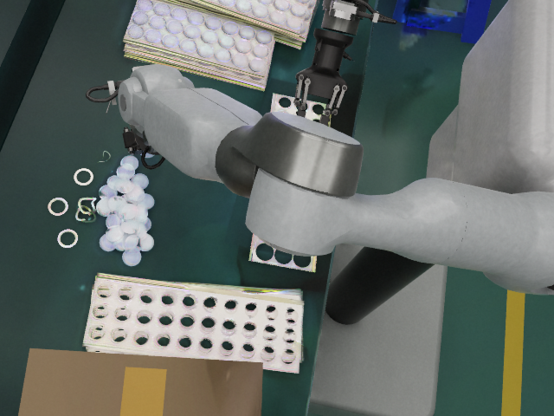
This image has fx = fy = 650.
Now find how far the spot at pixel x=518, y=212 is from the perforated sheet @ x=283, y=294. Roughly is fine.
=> 54 cm
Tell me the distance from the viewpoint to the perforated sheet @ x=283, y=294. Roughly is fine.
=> 114 cm
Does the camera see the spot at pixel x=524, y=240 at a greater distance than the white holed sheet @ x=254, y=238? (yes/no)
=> no
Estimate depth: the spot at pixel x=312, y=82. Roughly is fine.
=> 112 cm
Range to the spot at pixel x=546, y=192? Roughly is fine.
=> 72 cm
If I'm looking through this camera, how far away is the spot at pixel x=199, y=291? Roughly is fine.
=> 111 cm
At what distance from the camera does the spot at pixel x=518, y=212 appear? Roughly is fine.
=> 67 cm
